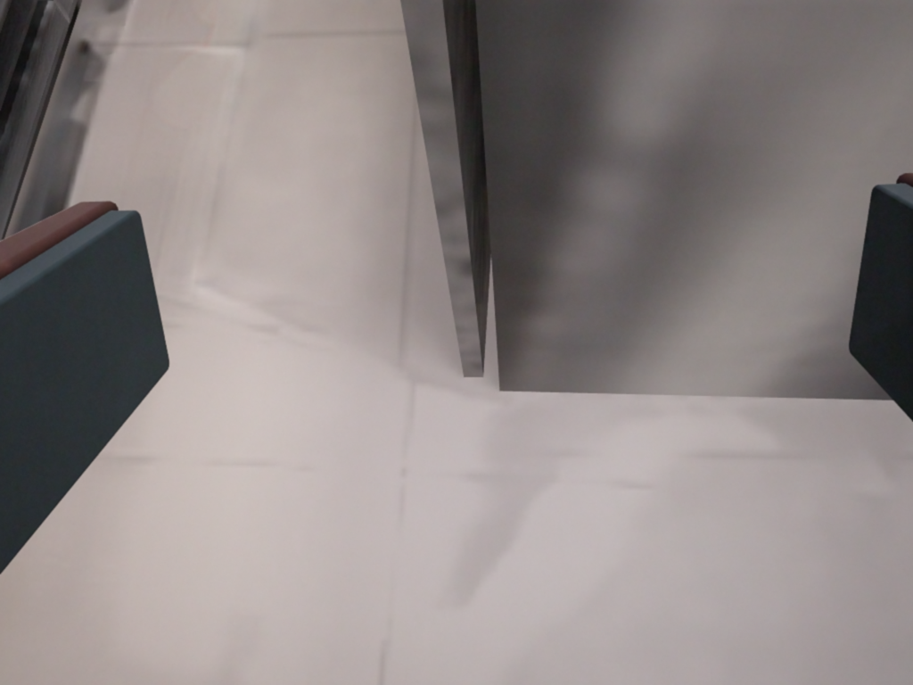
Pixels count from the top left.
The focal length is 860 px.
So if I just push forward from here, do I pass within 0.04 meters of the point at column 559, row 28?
yes
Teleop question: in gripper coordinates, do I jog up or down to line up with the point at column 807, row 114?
down
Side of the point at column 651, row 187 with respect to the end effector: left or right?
right
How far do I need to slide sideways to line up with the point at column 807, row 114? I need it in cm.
right: 16.2 centimeters
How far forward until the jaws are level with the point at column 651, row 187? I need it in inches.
16.1 inches
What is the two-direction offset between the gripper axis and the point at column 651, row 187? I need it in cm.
right: 9.4 centimeters; down: 8.9 centimeters
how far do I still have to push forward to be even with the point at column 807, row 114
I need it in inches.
14.2 inches
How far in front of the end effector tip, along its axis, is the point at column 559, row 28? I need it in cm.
32.1 centimeters
